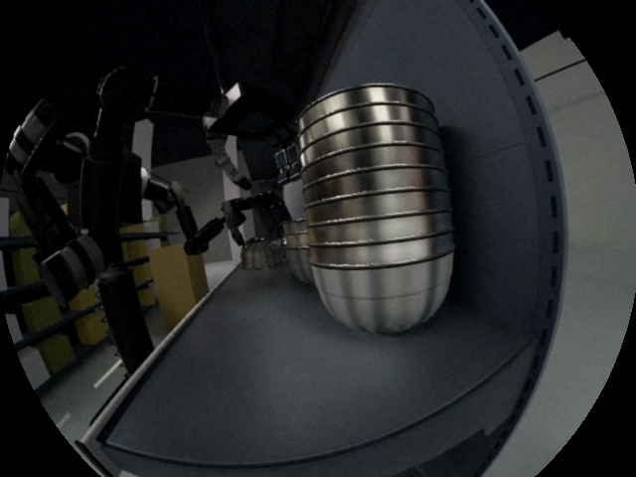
The spot at (332, 152) lies at roughly 14.8 cm from the camera.
From the viewpoint of this photo, the steel bowl at (250, 260) is 63.6 cm away.
From the viewpoint of this photo, the spot at (406, 327) is 16.0 cm away.
